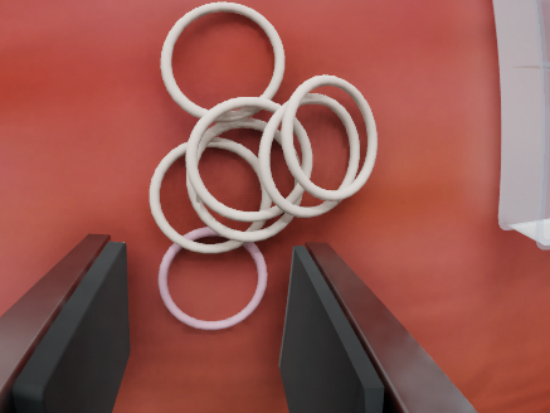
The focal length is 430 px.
- measured depth of pixel (14, 98): 6.6 cm
- measured depth of the pink ring at (248, 246): 7.6 cm
- measured depth of the off-white ring at (161, 220): 7.1 cm
- measured depth of pixel (101, 215): 7.3 cm
- measured depth of pixel (397, 304): 8.6 cm
